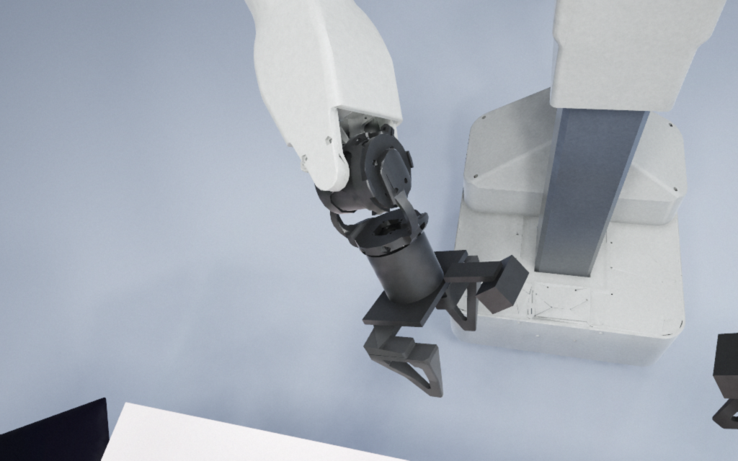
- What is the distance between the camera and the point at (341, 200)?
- 47 cm.
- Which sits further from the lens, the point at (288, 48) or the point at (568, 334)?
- The point at (568, 334).
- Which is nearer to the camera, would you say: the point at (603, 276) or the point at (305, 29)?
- The point at (305, 29).
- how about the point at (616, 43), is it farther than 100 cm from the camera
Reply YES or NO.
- NO.
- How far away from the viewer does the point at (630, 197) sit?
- 124 cm.
